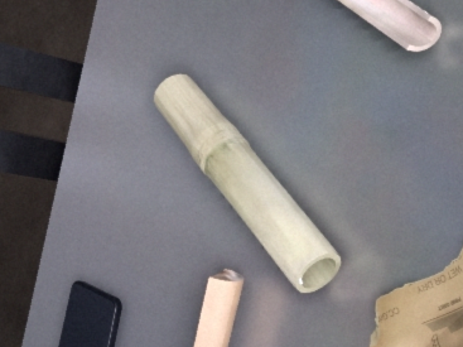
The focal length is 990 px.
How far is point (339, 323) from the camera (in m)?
0.74
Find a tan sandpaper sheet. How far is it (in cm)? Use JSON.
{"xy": [428, 314], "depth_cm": 68.1}
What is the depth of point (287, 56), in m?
0.82
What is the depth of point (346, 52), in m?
0.78
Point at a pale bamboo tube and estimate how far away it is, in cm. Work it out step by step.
Position in the image: (309, 271)
Endpoints: (225, 197), (264, 166)
Size in pixels = sqrt((264 - 225)^2 + (197 - 166)^2) = 50 px
Real size ≈ 4.0 cm
Depth = focal length * real size / size in pixels = 990 * 4.0 / 50 = 79.2 cm
